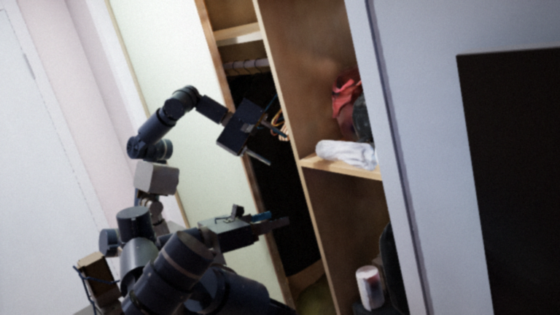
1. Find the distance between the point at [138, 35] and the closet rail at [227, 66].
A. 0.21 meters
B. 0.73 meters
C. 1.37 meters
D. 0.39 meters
D
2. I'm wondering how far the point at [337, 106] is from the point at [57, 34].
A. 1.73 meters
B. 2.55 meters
A
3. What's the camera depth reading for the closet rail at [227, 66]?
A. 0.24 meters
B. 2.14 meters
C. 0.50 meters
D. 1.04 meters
B
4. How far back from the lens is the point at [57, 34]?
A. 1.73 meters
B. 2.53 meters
B
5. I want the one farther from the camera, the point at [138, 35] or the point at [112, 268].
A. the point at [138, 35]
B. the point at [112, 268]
B
